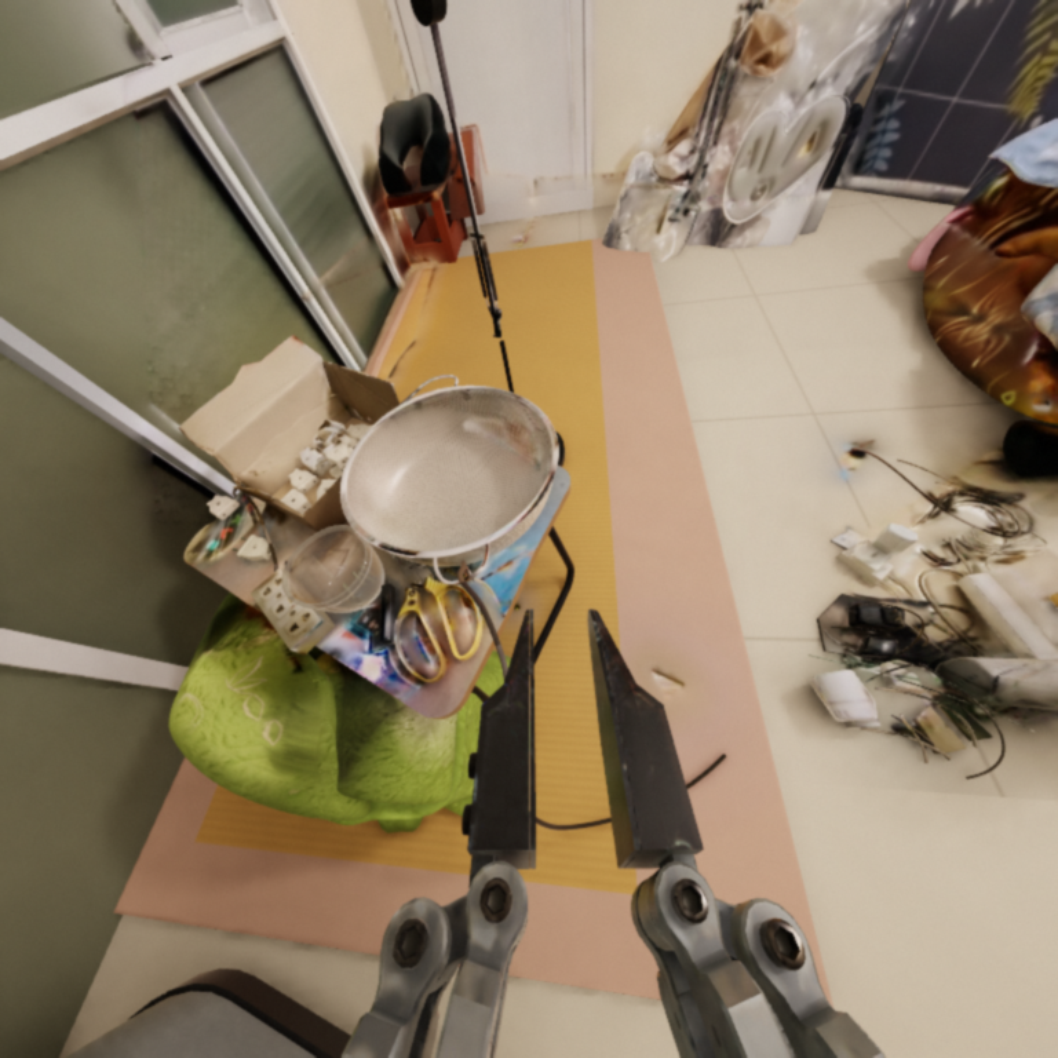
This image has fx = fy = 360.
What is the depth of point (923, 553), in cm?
74.6
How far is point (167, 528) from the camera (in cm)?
69.9
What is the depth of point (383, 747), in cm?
42.4
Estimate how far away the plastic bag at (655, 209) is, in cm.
153.3
